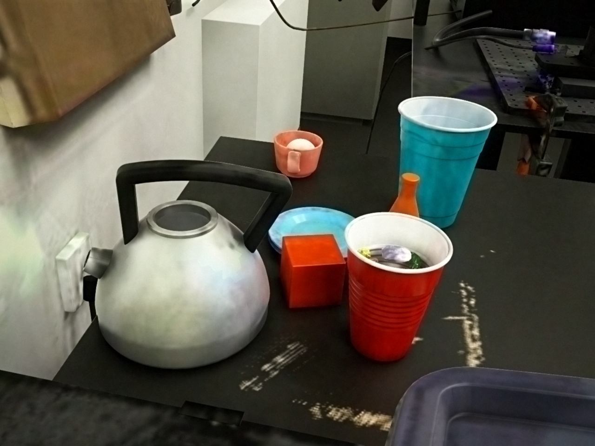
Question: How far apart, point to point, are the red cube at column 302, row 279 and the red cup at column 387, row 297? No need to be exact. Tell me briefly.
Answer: I'd say 4 inches.

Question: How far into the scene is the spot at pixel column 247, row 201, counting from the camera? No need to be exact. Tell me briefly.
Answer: 26 inches from the camera.

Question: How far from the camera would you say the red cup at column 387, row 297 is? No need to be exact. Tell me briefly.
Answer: That's 17 inches.

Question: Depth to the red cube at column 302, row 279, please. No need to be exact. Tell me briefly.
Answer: 20 inches, roughly.

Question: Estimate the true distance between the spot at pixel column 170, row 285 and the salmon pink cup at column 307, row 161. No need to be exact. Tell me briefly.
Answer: I'd say 13 inches.

